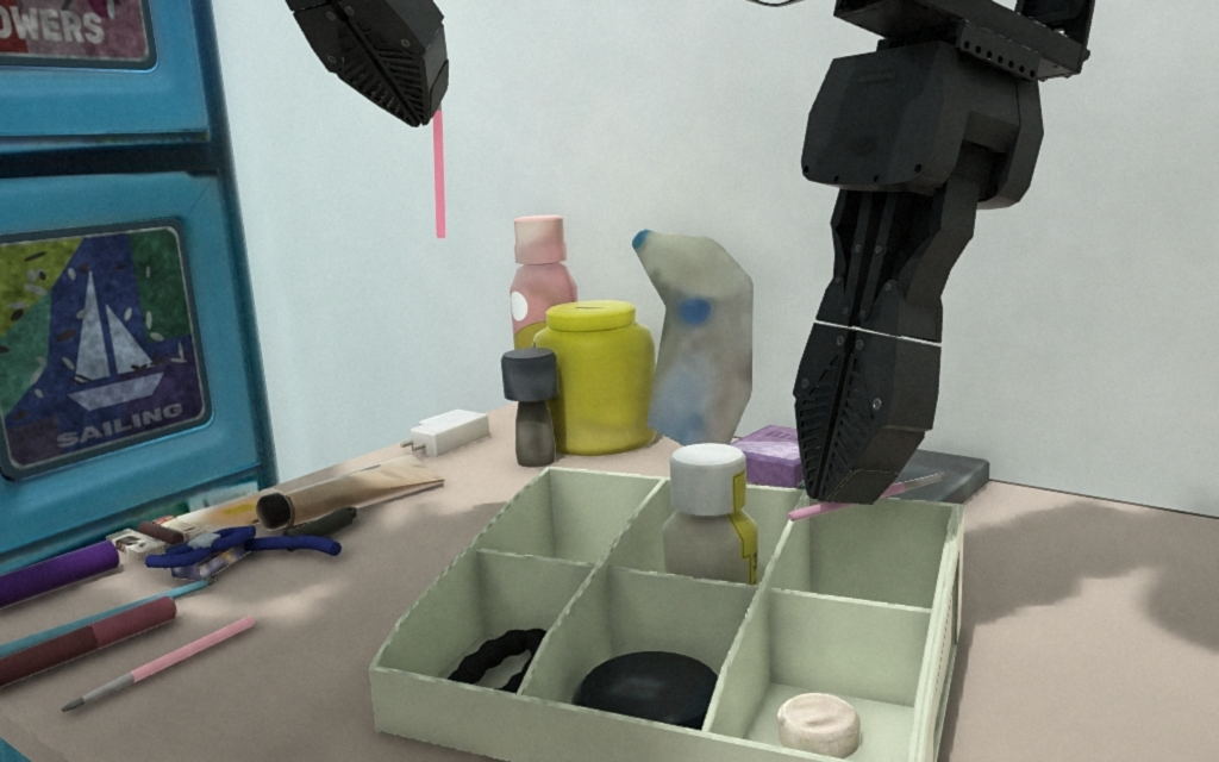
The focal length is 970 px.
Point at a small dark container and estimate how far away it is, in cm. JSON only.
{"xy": [532, 426], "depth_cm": 73.7}
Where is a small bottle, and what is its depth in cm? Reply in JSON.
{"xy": [712, 500], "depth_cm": 44.5}
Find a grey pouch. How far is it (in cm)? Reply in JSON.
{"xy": [685, 410], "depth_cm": 73.8}
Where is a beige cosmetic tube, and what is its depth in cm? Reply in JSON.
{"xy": [413, 479], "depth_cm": 69.8}
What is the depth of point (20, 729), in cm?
43.3
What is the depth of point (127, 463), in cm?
106.1
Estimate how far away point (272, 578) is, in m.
0.57
